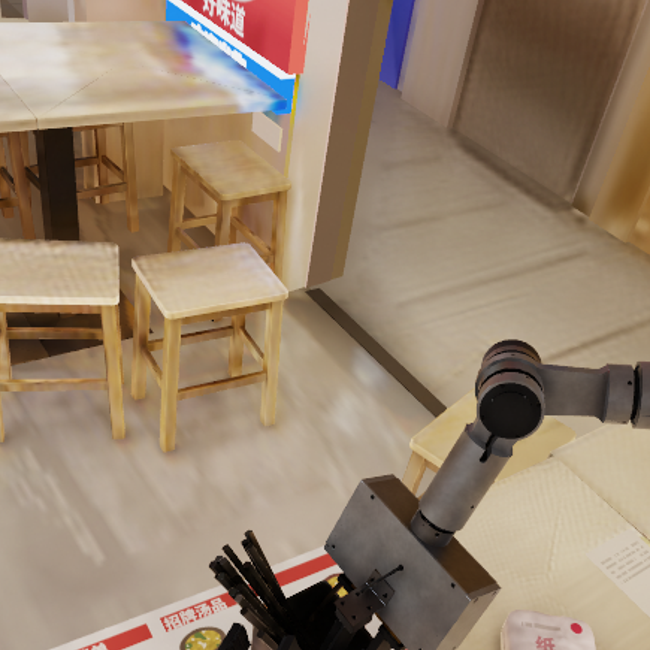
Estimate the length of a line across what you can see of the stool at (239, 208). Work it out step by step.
Actual size: about 38.5 cm
Edges: (170, 201), (286, 213)
Size in the image = sqrt((286 - 170)^2 + (213 - 201)^2) = 117 px
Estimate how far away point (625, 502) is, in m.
1.170
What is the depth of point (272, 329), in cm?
203.1
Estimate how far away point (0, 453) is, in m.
1.998
